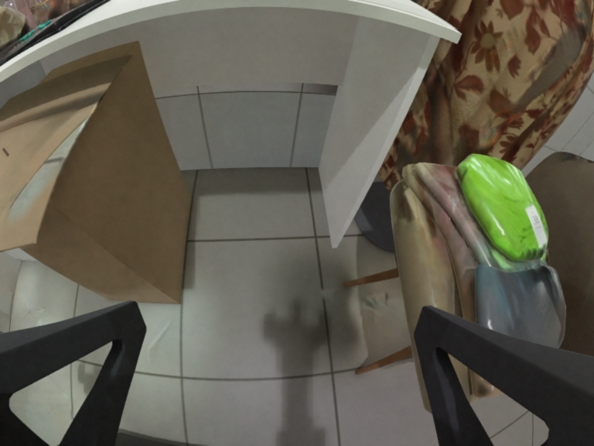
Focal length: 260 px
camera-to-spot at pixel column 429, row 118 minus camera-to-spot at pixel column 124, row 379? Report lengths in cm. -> Around 36.8 cm
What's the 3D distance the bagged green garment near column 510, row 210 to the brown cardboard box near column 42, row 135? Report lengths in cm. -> Around 69.3 cm
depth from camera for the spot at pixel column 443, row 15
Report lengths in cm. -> Around 29.6 cm
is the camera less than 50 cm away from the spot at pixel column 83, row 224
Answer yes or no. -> Yes
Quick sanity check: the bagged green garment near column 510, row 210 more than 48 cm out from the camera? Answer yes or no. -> No
